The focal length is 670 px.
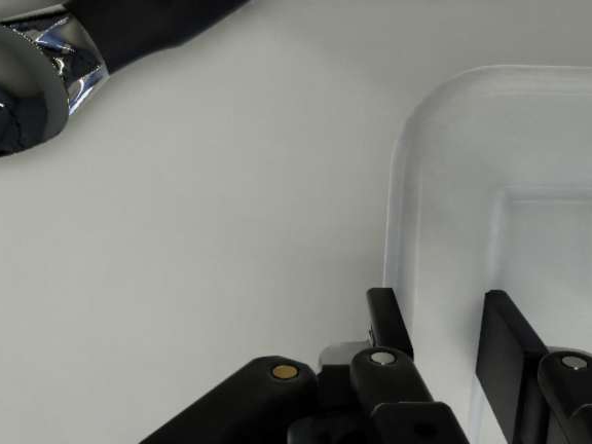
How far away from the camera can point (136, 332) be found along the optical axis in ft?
0.952

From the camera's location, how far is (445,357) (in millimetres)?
169

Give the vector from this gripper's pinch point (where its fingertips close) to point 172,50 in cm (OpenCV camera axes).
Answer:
(-8.1, -9.1, 8.4)

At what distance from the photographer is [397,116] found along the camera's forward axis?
0.911 ft

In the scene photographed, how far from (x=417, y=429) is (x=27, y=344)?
230 mm

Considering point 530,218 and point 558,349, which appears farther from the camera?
point 530,218

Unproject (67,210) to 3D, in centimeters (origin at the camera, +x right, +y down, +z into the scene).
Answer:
(-9.1, -0.5, 26.8)

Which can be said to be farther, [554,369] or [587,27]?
[587,27]

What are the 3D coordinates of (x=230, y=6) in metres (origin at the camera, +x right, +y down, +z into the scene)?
(-0.023, -0.074, 0.233)

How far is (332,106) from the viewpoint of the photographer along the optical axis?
0.892 feet

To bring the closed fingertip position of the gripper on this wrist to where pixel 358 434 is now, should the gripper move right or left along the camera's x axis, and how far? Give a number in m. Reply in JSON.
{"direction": "left", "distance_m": 0.023}

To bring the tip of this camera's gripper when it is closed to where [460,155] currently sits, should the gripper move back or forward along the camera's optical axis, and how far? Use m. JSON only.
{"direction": "back", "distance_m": 0.018}

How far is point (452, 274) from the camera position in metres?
0.162

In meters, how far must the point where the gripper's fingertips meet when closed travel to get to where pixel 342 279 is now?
0.128

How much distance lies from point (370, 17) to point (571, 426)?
194 millimetres

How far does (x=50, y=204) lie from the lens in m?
0.266

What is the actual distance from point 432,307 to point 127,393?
18.1 centimetres

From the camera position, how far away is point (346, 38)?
264 millimetres

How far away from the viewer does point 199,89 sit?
0.261 meters

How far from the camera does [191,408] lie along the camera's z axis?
4.22 inches

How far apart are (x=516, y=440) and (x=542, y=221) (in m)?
0.053

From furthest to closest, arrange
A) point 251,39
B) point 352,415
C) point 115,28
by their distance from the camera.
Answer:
point 251,39 → point 115,28 → point 352,415

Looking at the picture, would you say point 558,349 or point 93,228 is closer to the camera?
point 558,349

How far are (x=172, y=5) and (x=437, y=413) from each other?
17.4 centimetres

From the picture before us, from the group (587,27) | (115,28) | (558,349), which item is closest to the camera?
(558,349)

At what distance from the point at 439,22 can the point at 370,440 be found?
0.204m

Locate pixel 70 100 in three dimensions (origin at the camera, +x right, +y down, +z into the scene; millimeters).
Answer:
(-78, -42, 234)
